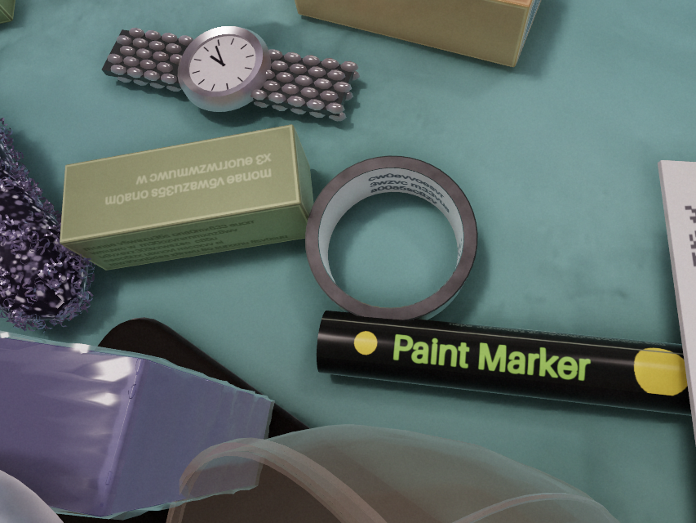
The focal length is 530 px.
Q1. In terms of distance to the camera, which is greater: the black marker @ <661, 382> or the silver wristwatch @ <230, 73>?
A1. silver wristwatch

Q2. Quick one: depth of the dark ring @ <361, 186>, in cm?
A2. 13.2

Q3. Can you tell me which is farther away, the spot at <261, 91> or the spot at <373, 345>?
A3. spot at <261, 91>

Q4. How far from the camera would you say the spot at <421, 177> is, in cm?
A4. 12.5

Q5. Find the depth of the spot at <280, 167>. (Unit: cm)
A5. 12.3

